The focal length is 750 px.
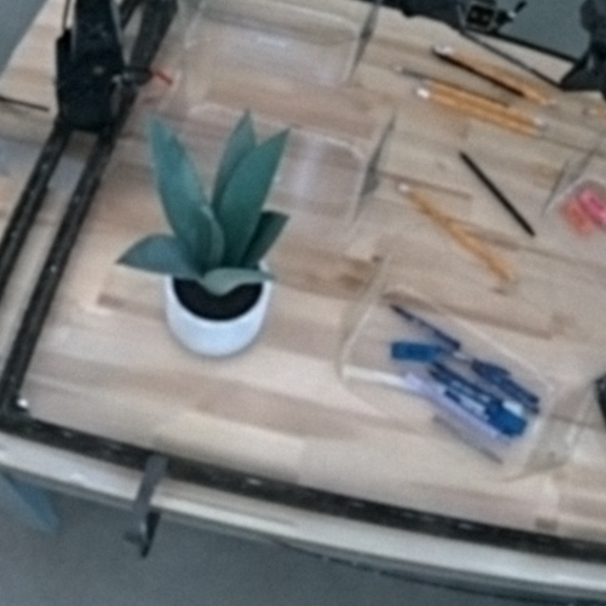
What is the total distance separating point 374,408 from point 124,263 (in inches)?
12.42

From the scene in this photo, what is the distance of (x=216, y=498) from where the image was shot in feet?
2.24

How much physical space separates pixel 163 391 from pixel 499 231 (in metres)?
0.44

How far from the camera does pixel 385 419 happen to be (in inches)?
29.39

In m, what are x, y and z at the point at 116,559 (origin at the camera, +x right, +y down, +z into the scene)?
(-0.383, 0.523, 1.435)

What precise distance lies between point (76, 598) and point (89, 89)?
106.8cm

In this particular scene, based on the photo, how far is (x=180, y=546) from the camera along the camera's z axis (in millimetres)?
1470

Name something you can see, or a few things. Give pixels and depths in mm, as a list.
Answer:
- green plant (233, 308): 703 mm

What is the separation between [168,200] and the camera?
2.123 feet

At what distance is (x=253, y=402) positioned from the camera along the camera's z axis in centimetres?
73.4

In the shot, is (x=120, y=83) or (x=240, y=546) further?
(x=240, y=546)

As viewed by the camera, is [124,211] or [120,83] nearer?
[124,211]

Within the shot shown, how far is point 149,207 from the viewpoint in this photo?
0.82 metres

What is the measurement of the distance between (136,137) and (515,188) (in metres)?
0.47

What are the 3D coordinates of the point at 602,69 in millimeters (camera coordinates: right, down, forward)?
(344, -271, 786)

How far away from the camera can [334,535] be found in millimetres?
684

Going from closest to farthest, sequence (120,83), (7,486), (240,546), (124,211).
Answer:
(124,211) < (120,83) < (7,486) < (240,546)

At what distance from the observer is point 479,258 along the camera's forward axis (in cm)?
85.7
